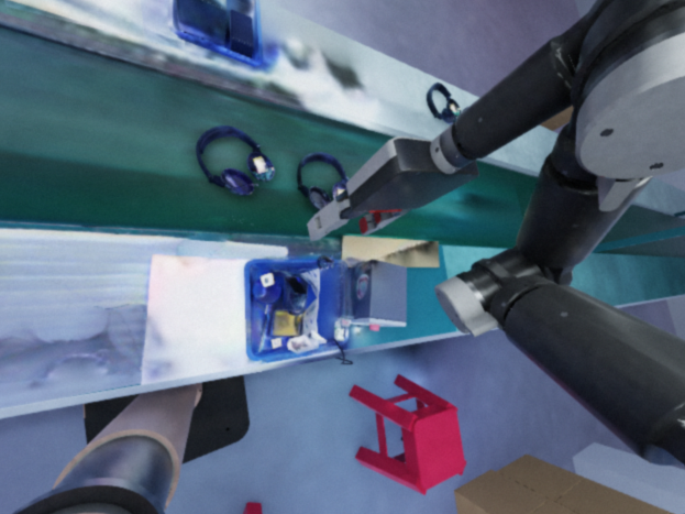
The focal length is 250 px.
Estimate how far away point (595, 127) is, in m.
0.127
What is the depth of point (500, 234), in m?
1.104
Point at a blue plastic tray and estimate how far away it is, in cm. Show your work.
Pixel: (332, 288)
Endpoints: (245, 309), (348, 309)
Size in the image = 348 - 245 = 103 px
Physical size ~ 26.8 cm
Distance from the camera = focal length * physical size / size in the image = 250 * 26.8 / 103 = 65.0 cm
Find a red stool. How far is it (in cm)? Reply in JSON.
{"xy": [437, 427], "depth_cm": 113.1}
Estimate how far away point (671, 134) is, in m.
0.119
